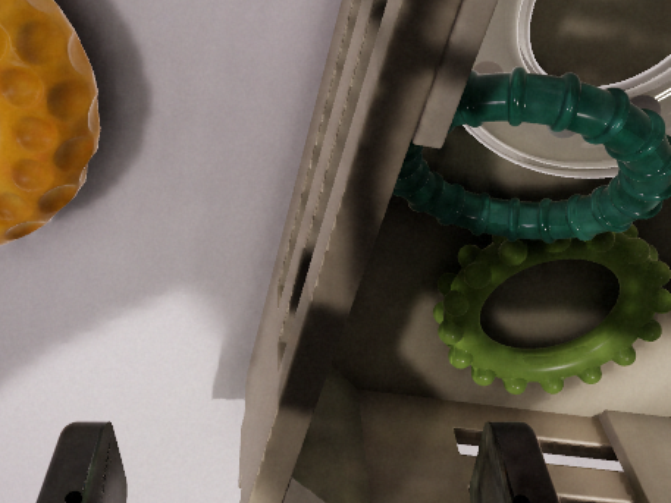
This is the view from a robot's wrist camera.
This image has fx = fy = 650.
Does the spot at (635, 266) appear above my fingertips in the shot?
Yes
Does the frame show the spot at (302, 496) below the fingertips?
Yes
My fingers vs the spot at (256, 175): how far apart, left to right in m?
Left: 0.011 m
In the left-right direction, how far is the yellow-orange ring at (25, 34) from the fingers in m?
Left: 0.056 m
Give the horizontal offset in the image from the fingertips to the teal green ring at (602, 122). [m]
Right: 0.057 m
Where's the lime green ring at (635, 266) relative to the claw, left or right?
Right
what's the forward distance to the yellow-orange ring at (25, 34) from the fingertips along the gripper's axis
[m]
Approx. 0.059 m
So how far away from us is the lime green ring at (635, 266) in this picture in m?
Approx. 0.178 m
